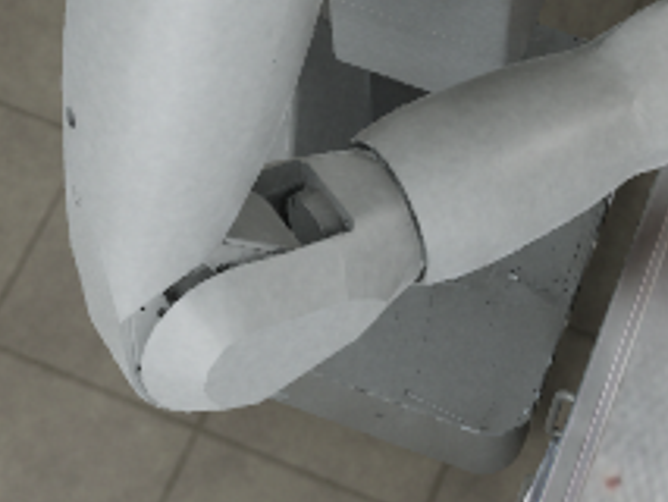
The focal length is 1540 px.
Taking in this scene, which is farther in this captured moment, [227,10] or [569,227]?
[569,227]

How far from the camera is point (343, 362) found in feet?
5.556

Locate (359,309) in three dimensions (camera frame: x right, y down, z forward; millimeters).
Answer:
(14, 32, 844)

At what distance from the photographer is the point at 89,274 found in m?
0.821

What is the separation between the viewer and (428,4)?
46.60 inches

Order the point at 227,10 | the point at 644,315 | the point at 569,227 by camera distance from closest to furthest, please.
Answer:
the point at 227,10
the point at 644,315
the point at 569,227

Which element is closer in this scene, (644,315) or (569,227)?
(644,315)

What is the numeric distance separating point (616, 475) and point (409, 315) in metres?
0.658

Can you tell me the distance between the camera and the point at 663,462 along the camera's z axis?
1067mm

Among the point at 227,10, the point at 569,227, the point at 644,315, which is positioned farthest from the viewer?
the point at 569,227

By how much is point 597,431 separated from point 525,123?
11.63 inches

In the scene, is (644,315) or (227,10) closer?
(227,10)

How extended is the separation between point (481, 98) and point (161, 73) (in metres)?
0.249

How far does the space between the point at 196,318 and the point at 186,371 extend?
0.031 m

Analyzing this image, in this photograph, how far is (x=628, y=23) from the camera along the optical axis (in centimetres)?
90.9

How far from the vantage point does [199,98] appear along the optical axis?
2.287 ft

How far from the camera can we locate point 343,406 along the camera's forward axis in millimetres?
1772

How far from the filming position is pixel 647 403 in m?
1.082

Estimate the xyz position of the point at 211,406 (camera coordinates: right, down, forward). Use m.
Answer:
(-0.065, 0.083, 0.840)

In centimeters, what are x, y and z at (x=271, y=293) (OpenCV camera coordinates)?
(-3.2, 2.2, 81.8)

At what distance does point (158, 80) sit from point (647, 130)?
33.5 cm

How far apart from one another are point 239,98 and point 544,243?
1066mm

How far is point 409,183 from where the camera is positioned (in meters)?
0.854
